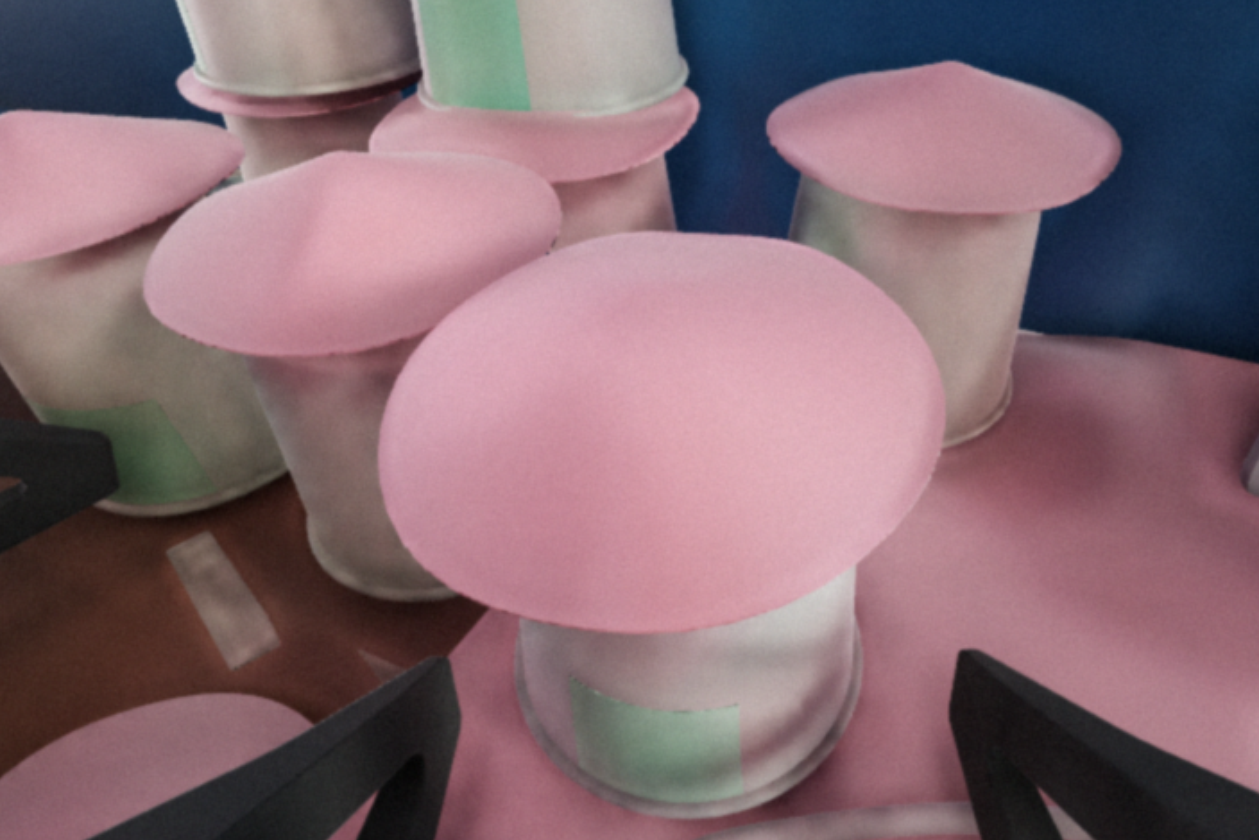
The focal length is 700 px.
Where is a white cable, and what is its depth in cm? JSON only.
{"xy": [960, 817], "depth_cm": 11.6}
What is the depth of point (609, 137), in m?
0.161
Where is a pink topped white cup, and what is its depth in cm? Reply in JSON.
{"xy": [650, 409], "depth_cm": 8.0}
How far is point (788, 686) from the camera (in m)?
0.108
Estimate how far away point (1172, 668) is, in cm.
13.9
